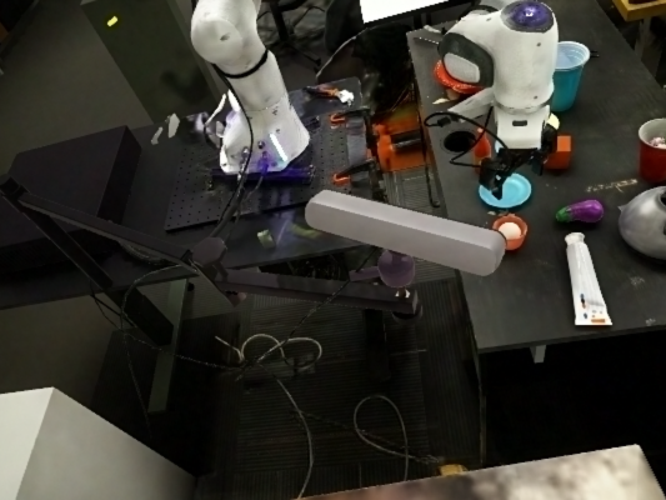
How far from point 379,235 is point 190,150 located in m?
1.06

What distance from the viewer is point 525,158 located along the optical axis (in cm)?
91.7

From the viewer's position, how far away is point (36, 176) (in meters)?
1.34

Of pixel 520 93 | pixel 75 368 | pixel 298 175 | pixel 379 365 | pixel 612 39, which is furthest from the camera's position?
pixel 75 368

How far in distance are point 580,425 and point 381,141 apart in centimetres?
145.1

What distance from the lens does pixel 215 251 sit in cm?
55.5

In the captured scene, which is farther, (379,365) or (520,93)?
(379,365)

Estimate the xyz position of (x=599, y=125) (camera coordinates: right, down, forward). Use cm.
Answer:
(56.7, -26.5, 110.8)

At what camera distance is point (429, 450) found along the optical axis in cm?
150.2

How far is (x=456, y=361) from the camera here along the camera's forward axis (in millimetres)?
1650

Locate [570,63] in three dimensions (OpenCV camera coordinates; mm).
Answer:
(518, -408, 1134)

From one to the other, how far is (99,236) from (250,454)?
0.86m

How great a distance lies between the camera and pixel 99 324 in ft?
6.97

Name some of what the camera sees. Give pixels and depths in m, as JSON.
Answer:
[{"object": "white toothpaste tube", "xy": [591, 305], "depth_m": 0.847}]

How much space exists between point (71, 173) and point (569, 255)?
118.1cm

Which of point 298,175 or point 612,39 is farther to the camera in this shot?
point 612,39

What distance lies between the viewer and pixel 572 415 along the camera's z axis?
4.823 ft

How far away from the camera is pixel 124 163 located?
1.34m
